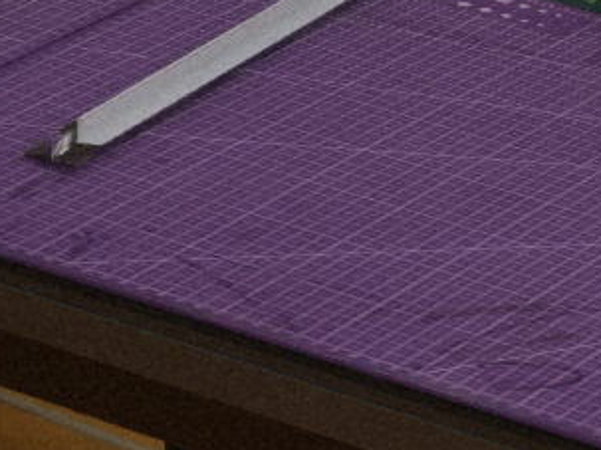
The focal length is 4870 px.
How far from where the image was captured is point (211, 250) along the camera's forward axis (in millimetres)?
2182

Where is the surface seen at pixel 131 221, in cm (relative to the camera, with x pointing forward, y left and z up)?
(220.8, 7.6, 0.2)

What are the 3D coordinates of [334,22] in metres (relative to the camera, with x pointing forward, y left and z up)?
(2.458, -0.017, 0.102)

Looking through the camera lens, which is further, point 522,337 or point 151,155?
point 151,155

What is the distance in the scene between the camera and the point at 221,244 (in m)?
2.189

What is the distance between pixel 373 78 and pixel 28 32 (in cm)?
17.4

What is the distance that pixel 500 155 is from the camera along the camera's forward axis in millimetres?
2307

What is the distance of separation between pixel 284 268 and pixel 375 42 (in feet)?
0.961

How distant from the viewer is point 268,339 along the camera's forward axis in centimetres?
210.0

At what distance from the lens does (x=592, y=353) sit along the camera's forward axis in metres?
2.103

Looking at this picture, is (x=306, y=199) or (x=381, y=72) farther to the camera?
(x=381, y=72)

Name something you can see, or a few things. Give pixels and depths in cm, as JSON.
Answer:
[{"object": "long metal ruler", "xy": [92, 125], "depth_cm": 229.2}]

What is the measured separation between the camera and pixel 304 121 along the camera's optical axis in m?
2.332

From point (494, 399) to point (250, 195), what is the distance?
0.233 metres

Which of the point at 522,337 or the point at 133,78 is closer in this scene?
the point at 522,337

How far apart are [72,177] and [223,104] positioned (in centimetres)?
12.3

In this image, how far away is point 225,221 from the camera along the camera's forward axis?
2214 mm

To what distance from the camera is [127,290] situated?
2.137 m
